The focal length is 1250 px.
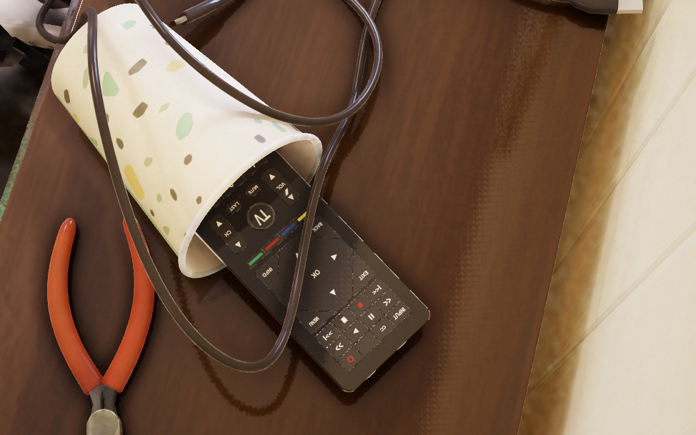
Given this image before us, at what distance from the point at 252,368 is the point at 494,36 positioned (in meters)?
0.229

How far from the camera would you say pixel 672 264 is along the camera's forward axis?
46.1 centimetres

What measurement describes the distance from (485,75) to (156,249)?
188 mm

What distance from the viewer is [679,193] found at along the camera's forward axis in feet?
1.581

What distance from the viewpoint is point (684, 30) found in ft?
1.845

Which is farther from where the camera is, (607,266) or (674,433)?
(607,266)

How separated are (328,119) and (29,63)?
367 mm

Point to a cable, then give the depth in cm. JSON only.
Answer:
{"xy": [194, 335], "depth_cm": 49.8}

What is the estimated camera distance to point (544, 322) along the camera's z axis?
81.5cm

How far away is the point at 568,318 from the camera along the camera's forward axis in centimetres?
70.5

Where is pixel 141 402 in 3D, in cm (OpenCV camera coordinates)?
(-9.7, 8.7, 58.7)

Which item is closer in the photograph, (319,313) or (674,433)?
(674,433)

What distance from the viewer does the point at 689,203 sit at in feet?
1.507

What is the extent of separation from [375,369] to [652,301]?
14.0cm

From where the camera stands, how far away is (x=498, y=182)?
61.9 centimetres

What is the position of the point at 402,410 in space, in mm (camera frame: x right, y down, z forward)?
(26, 91, 587)

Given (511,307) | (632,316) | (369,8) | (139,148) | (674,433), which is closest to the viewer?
(674,433)

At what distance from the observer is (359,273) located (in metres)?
0.577
